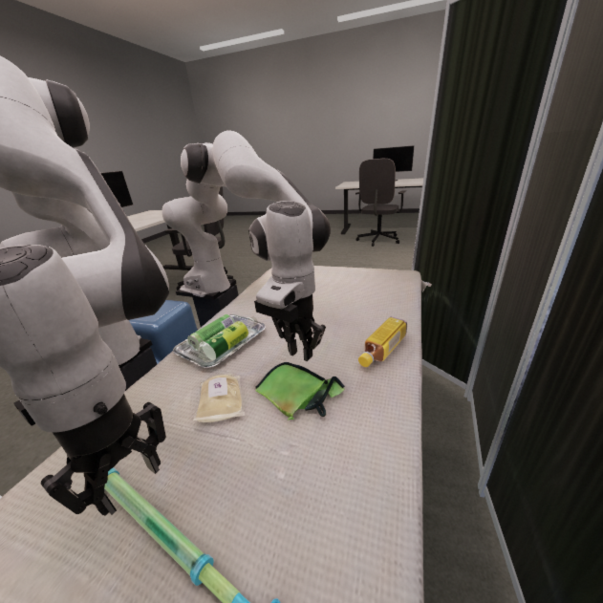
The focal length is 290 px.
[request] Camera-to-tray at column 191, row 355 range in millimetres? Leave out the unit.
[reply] 873
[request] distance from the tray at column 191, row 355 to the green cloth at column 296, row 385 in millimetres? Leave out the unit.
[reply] 369
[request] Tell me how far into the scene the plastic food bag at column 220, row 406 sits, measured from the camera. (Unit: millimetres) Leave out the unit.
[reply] 648
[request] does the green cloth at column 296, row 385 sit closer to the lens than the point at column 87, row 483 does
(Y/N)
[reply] N.
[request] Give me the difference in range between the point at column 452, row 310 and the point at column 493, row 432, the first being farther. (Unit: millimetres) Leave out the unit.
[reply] 413
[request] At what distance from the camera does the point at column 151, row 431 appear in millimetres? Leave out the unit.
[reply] 434
